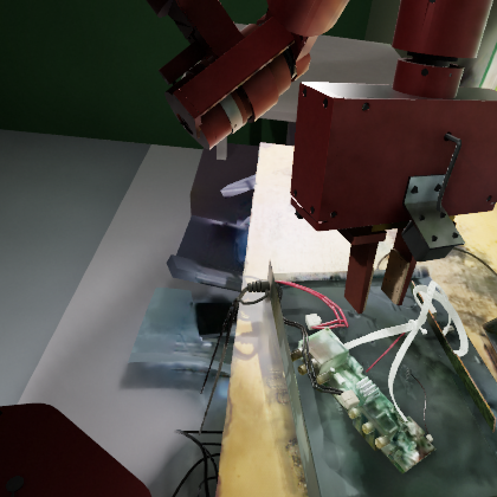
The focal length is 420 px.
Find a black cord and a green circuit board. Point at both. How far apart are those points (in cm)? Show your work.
Black cord: pixel (265, 285), depth ≈ 44.5 cm
Green circuit board: pixel (339, 365), depth ≈ 40.8 cm
Gap across the image ≈ 10.8 cm
Depth gap = 44.5 - 40.8 = 3.7 cm
Distance = √(gap across the image² + depth gap²) = √(10.8² + 3.7²) = 11.4 cm
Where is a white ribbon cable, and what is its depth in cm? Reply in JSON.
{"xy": [428, 299], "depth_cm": 38.5}
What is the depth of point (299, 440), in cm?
34.3
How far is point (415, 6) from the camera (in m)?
0.209
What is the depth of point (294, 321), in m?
0.452
